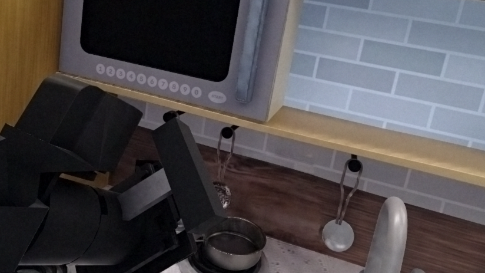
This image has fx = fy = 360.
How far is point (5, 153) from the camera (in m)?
0.179
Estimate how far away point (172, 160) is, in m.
0.288
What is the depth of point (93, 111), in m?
0.241
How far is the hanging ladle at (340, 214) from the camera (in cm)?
55.0
